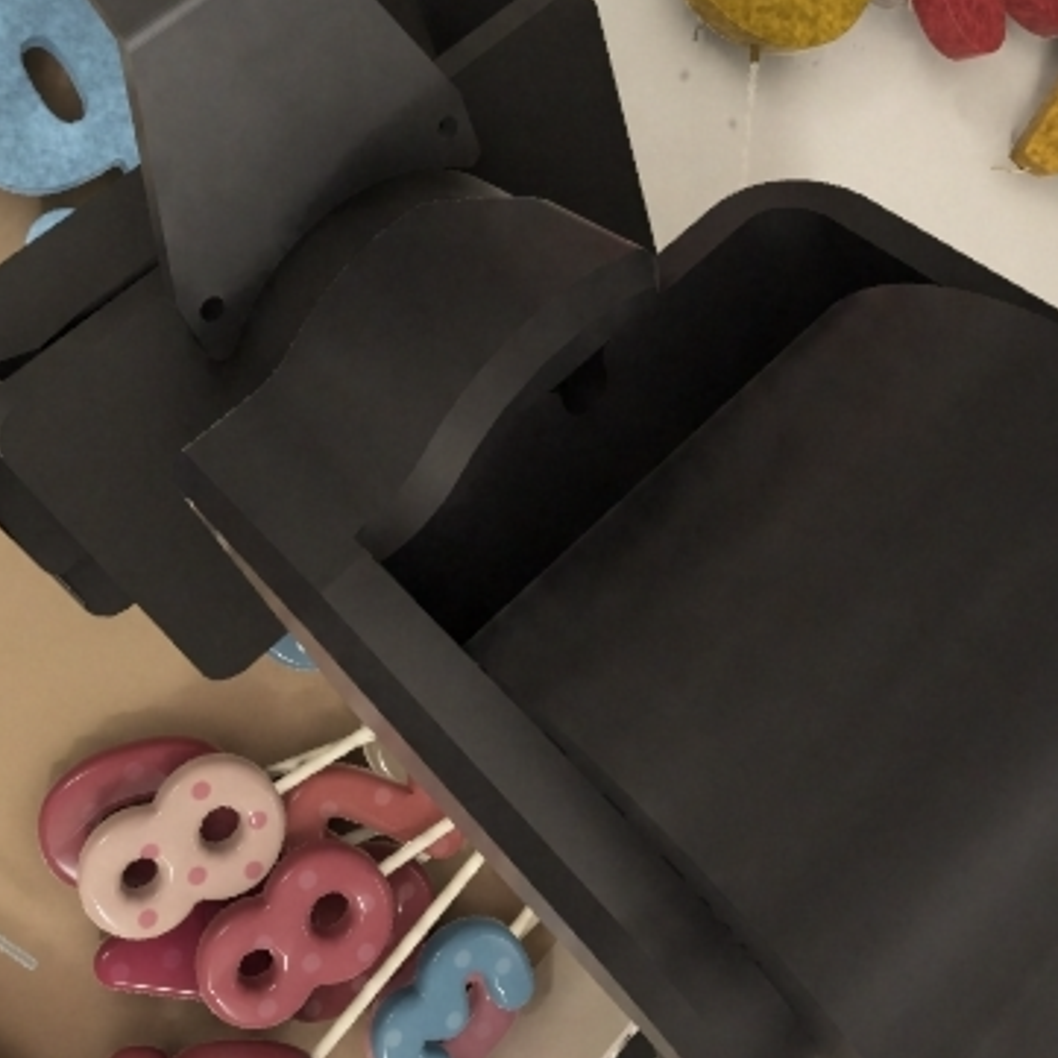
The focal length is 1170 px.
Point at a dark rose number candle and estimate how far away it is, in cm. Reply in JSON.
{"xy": [232, 994], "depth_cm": 27.1}
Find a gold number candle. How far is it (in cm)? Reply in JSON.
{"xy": [740, 7], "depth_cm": 31.5}
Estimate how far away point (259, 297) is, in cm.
15.1
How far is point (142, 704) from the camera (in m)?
0.287
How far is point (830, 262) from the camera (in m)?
0.131
